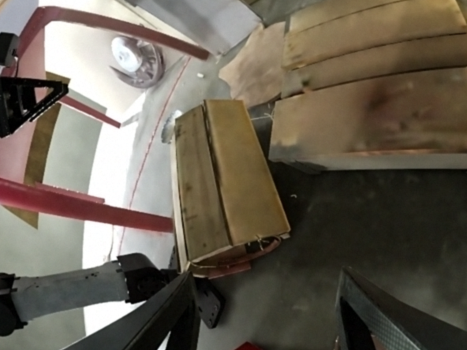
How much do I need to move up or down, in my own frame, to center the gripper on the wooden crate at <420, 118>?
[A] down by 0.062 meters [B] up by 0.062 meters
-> B
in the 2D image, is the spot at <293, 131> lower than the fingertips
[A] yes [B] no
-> B
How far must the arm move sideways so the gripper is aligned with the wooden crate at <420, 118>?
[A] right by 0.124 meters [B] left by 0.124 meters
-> A
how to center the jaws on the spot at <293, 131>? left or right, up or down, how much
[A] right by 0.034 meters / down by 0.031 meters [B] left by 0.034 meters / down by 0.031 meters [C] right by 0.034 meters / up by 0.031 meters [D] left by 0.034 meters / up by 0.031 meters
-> C
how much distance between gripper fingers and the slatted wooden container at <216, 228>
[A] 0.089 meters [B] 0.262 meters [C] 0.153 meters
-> C
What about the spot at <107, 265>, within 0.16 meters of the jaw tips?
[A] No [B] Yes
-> A
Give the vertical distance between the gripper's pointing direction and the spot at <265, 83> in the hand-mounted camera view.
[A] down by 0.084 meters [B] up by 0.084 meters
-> B
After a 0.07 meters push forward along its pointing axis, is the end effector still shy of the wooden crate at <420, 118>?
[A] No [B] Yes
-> B
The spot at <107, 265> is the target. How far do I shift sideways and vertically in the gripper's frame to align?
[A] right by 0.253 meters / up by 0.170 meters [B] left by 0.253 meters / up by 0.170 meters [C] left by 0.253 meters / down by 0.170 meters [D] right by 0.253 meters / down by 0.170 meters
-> C
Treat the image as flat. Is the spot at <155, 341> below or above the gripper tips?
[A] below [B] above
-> A
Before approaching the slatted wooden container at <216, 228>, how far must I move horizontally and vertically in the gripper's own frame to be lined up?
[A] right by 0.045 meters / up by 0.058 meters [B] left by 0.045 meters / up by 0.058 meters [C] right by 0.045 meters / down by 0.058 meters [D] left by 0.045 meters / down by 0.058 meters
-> D
